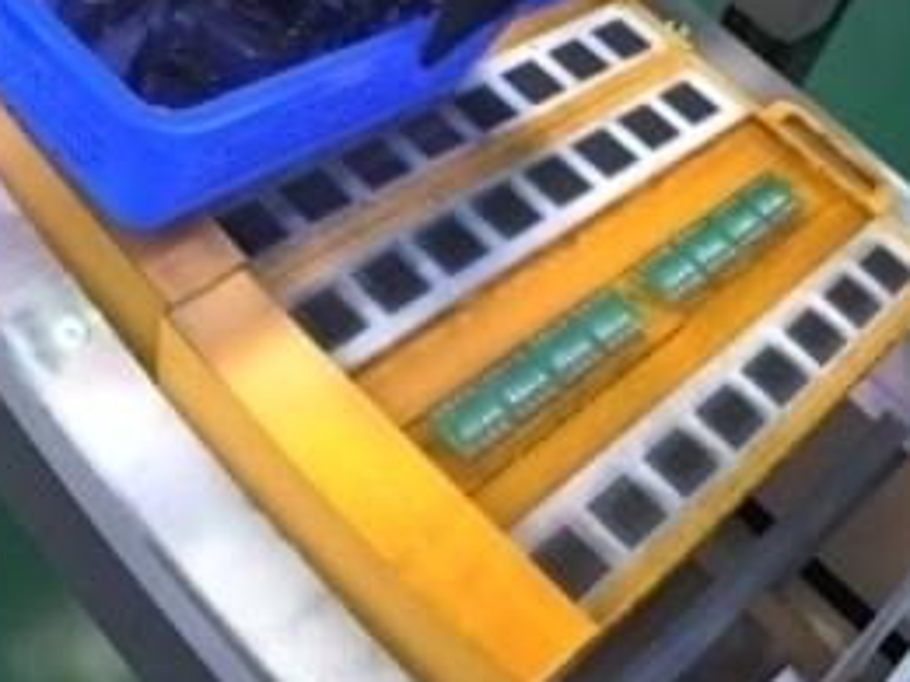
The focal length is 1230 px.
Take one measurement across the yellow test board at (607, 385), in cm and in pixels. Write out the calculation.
Real size ≈ 30.4 cm
Edges: (428, 196), (729, 514)
Size in pixels = √((729 − 428)² + (514 − 196)²) = 438 px
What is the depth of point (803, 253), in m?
0.97
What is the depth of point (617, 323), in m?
0.85
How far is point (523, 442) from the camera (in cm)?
77.0
